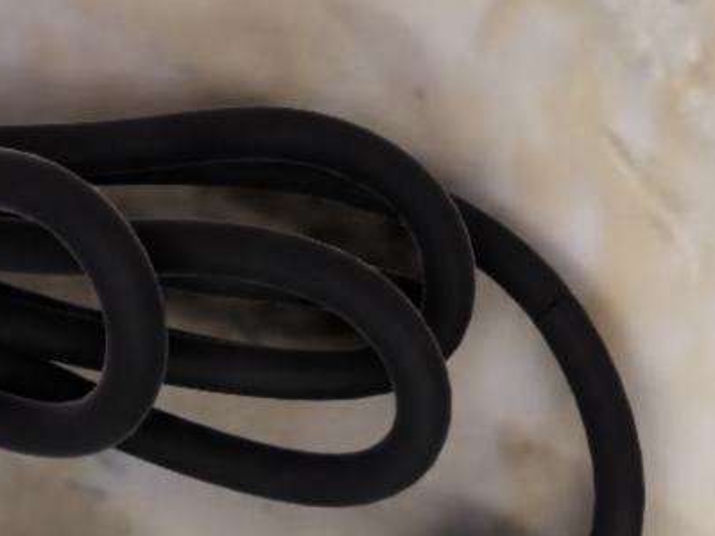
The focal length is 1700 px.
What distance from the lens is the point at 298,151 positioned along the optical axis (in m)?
0.220

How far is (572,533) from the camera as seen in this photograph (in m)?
0.245

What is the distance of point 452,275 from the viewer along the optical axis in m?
0.227

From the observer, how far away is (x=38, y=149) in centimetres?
22.4

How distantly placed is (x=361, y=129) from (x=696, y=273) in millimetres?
52

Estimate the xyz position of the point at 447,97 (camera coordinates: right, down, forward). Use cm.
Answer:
(1.3, -2.4, 23.9)

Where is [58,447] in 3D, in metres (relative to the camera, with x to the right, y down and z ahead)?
(-0.037, 0.022, 0.218)

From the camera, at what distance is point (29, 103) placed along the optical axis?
9.89 inches

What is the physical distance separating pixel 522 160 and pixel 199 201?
0.047 m

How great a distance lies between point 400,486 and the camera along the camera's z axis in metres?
0.216

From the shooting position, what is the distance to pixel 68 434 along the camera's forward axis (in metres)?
0.215

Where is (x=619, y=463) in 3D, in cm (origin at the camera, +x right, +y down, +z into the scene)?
(3.5, 2.6, 22.6)

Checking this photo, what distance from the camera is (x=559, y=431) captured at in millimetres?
243

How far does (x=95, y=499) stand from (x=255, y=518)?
24 mm

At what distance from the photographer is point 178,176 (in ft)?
0.777

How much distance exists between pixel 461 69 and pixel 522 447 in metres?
0.055
